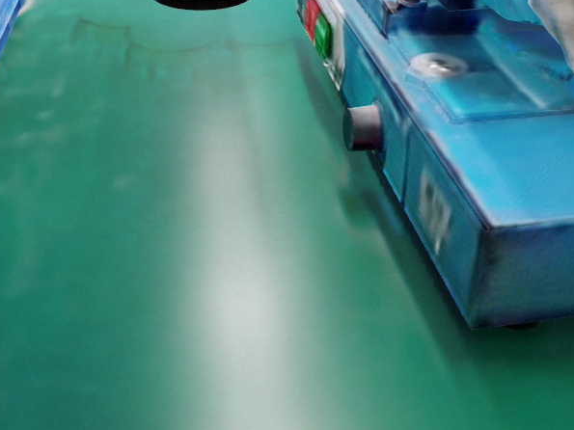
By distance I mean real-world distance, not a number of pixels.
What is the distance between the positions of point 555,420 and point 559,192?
0.227ft

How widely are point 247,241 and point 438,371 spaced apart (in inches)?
3.68

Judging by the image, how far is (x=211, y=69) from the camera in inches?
16.59

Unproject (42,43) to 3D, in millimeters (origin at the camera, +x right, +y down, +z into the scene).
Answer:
(-149, -105, 448)

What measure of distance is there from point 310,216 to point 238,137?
0.073 metres

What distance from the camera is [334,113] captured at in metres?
0.381

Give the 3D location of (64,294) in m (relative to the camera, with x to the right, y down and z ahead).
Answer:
(-0.081, 0.029, 0.264)

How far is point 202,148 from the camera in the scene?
1.145ft

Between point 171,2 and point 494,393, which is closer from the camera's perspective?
point 494,393

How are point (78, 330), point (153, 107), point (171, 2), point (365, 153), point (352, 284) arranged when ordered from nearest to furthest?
point (78, 330)
point (352, 284)
point (171, 2)
point (365, 153)
point (153, 107)

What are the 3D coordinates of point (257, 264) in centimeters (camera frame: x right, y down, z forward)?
(-1.1, 1.9, 28.0)

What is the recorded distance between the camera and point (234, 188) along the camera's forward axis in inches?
12.68

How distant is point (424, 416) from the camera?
8.76 inches

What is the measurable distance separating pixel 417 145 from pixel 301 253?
0.065 metres

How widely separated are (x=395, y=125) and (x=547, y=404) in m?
0.111

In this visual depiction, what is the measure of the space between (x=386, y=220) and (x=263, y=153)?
7.4 centimetres

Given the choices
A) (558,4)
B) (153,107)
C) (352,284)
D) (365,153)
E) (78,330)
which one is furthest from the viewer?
(153,107)

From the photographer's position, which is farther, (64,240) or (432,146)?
(64,240)

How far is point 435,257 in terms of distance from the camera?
0.251 m

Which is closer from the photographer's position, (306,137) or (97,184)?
(97,184)

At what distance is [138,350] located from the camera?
9.55 inches

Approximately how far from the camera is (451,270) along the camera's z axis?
236 millimetres

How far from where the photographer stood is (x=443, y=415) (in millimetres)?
223
